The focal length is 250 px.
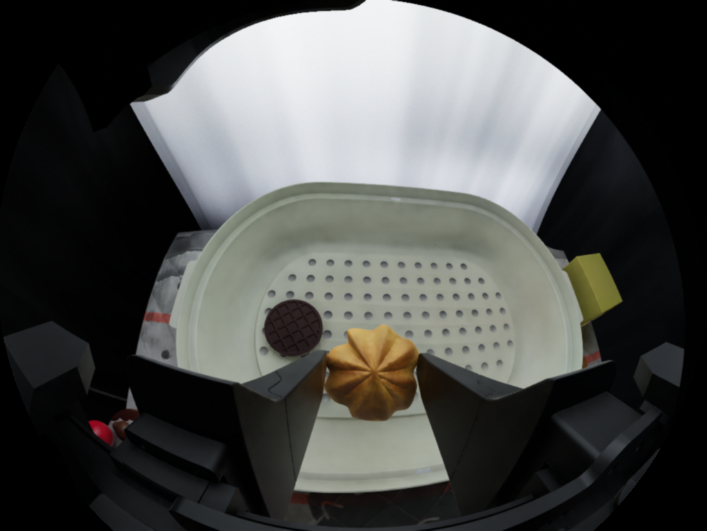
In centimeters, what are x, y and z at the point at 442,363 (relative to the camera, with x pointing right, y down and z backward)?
(3.4, 3.7, -8.4)

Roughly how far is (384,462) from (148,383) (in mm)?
135

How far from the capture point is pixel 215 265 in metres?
0.16

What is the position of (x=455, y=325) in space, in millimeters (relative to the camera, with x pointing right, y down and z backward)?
(85, 50, -190)

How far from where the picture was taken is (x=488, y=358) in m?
0.17

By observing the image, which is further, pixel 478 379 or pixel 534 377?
pixel 534 377

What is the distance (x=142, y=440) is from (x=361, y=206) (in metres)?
0.21

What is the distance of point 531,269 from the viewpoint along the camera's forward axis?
19.5 centimetres

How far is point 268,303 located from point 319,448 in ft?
0.38

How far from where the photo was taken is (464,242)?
0.770 feet

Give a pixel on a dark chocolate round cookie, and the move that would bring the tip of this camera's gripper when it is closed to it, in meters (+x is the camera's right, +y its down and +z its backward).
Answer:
(292, 331), offset (-0.052, 0.005, -0.071)

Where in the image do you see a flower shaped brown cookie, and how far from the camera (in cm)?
[390, 361], 9.4 cm

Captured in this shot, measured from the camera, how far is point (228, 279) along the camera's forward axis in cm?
17.9

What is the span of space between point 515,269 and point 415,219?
11.5cm

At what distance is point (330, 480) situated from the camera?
9.6cm

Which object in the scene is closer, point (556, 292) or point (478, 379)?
point (478, 379)

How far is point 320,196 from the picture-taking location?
8.16 inches

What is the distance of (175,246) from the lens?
0.22 metres

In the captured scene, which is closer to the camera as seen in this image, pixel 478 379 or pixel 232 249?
pixel 478 379
